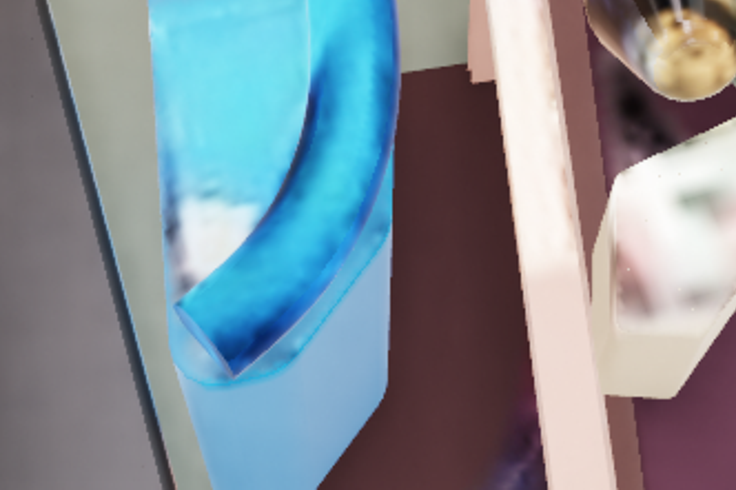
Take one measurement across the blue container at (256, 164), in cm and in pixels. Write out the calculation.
Physical size ≈ 7.7 cm
Endpoints: (157, 167), (392, 161)
Size in the image = sqrt((392 - 157)^2 + (167 - 161)^2) = 235 px
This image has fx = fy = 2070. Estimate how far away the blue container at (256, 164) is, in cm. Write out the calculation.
Distance from the camera = focal length * physical size / size in the image = 2070 * 7.7 / 235 = 67.8 cm
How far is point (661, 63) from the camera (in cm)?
59.7
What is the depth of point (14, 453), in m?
0.671
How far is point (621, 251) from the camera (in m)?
0.588
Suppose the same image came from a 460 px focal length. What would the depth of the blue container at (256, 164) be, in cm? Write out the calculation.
Distance from the camera = focal length * physical size / size in the image = 460 * 7.7 / 235 = 15.1 cm
